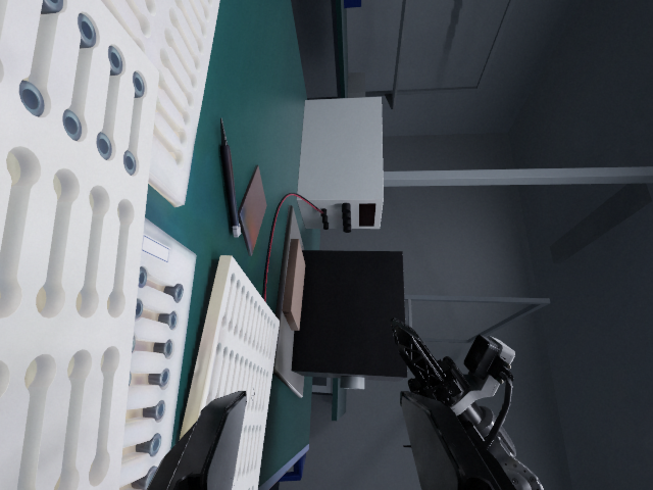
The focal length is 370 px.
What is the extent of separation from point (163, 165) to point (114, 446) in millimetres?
146

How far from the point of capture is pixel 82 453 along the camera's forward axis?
4.68 inches

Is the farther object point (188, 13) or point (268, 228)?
point (268, 228)

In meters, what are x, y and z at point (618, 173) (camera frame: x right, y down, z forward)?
(0.825, -0.204, 1.084)

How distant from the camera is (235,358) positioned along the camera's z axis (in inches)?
12.93

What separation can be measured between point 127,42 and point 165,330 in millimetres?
138

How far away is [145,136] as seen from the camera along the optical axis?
0.160 m

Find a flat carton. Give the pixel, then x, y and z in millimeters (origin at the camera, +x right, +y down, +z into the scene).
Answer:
(294,267), at (-51, 36, 574)

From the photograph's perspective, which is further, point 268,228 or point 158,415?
point 268,228

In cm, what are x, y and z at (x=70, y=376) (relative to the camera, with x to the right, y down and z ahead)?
(-8.8, 4.5, 12.3)

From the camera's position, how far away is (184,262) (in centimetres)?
21.7

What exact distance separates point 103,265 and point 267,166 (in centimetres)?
36.9

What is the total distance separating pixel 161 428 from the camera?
190mm

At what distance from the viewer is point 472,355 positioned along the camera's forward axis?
44.6cm

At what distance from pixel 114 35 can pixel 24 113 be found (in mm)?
60

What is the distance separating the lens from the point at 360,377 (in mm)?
661

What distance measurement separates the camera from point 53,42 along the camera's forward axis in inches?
4.36

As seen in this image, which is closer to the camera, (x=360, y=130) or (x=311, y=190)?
(x=311, y=190)
